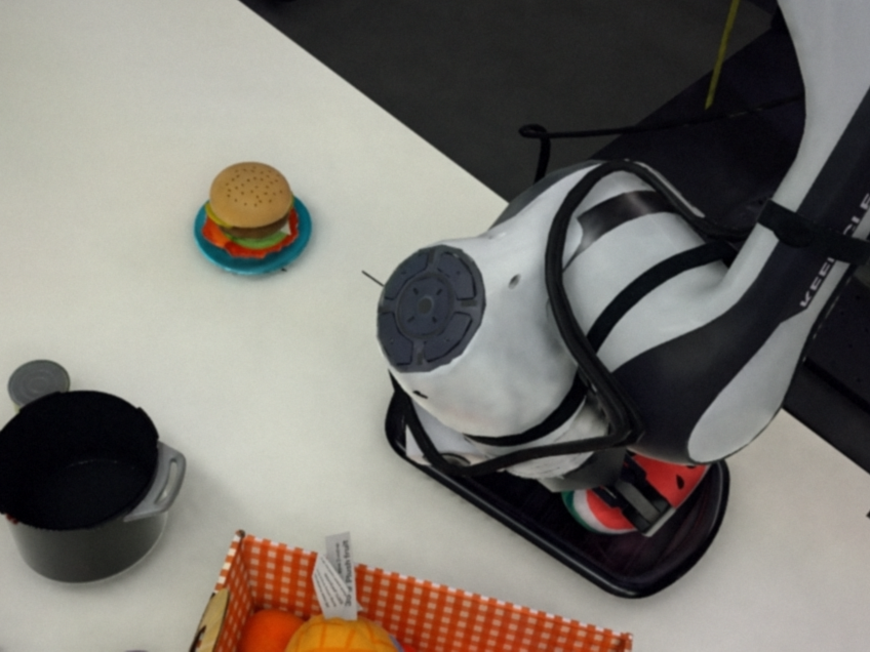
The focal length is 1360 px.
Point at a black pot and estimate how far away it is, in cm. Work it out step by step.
Position in the image: (95, 514)
Edge pixels: (1, 514), (112, 394)
Size in pixels = sqrt((112 - 1)**2 + (514 - 394)**2) = 163 px
Real size ~ 11.3 cm
Distance from the camera = focal length * real size / size in pixels = 1360 * 11.3 / 163 = 94.3 cm
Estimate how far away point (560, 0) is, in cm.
256.4
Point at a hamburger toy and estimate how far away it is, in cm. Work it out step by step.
Position in the image: (260, 225)
Edge pixels: (250, 161), (250, 257)
Size in pixels = 257 - 161 = 96 px
Real size ~ 7.8 cm
Distance from the camera = focal length * real size / size in pixels = 1360 * 7.8 / 96 = 110.5 cm
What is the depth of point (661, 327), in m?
0.677
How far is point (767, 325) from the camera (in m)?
0.654
